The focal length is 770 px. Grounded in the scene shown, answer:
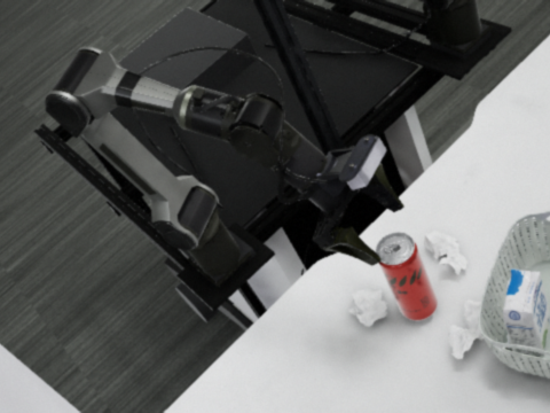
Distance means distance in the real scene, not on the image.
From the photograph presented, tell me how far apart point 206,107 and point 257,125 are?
64 millimetres

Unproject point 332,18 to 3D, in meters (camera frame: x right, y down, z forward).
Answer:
(0.125, -0.407, 1.678)

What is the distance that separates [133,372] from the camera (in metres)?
2.247

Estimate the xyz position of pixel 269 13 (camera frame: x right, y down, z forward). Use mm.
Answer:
(-8, -296, 1180)

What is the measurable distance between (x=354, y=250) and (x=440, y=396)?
23.9 centimetres

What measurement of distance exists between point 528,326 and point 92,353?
1661 millimetres

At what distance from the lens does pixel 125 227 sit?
105.46 inches

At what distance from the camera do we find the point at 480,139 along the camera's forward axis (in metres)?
1.319

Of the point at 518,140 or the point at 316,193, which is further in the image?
the point at 518,140

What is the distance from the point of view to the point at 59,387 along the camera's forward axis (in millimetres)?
2315

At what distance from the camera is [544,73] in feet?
4.471

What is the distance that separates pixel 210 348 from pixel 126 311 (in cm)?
36.2

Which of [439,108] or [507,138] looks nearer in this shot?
[507,138]

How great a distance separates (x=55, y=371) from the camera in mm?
2362

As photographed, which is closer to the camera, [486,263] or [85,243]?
[486,263]

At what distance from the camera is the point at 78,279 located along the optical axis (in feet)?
8.515

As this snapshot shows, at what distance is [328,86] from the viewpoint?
1573mm

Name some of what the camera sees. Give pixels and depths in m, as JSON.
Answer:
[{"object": "crumpled white tissue", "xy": [366, 305], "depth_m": 1.160}, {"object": "drink can", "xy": [409, 285], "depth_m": 1.062}]
